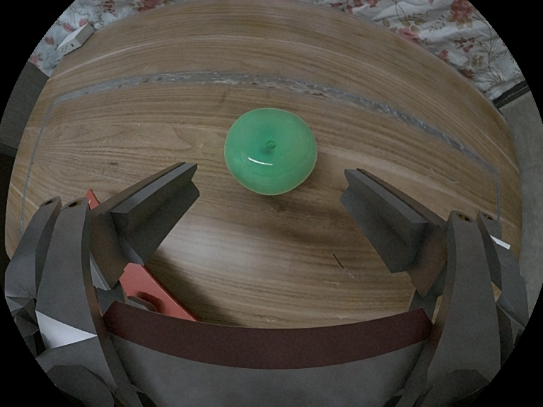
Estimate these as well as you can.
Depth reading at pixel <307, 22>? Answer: 22.7 cm
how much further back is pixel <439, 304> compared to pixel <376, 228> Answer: 11.3 cm
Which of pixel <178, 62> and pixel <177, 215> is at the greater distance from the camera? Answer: Pixel <178, 62>
